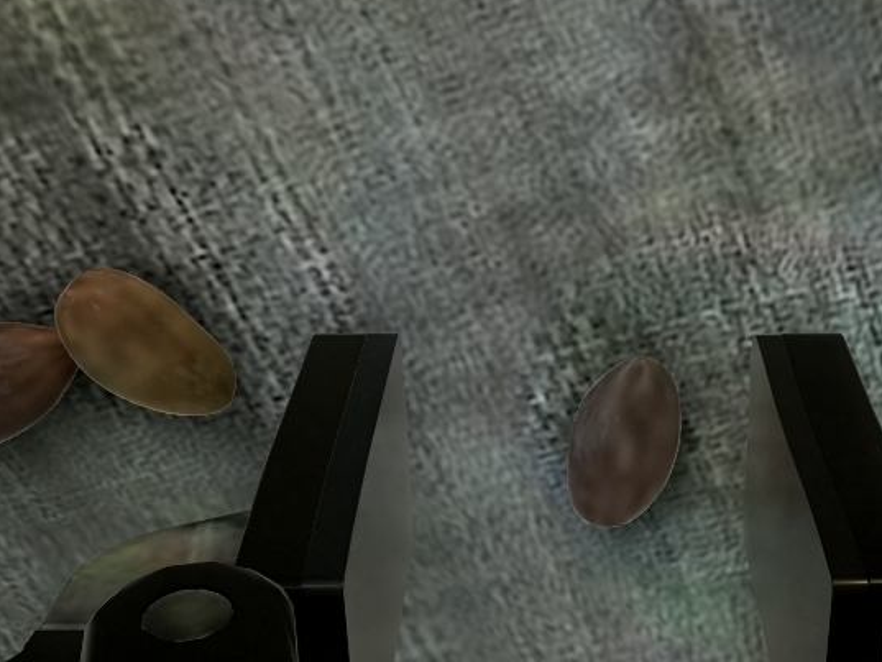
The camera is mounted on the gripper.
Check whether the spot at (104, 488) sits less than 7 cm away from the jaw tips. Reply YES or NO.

YES

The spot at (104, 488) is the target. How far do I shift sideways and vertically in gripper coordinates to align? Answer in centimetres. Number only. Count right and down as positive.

[-4.8, 1.5]

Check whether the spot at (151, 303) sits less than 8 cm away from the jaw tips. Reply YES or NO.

YES

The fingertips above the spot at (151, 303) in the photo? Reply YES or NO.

NO

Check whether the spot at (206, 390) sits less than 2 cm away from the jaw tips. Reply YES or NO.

NO

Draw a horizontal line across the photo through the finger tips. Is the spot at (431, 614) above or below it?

below

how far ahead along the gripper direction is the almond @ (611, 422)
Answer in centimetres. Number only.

0.7

